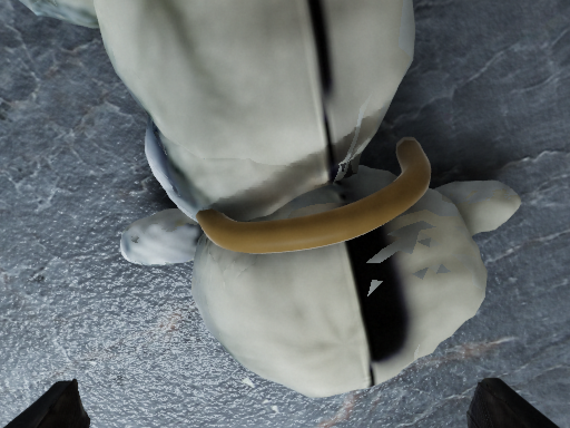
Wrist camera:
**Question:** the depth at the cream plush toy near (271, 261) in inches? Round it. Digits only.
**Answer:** 5

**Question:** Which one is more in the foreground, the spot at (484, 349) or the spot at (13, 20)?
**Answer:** spot at (13, 20)

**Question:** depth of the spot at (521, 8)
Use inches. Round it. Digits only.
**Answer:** 7

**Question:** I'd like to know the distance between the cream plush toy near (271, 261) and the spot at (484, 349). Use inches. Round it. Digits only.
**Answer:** 6

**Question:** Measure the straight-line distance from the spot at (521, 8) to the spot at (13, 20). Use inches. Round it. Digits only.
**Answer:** 8

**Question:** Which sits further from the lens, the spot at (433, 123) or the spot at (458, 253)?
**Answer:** spot at (433, 123)

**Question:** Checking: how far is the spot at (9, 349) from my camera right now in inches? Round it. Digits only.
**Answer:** 9

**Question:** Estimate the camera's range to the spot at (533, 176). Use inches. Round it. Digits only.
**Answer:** 8

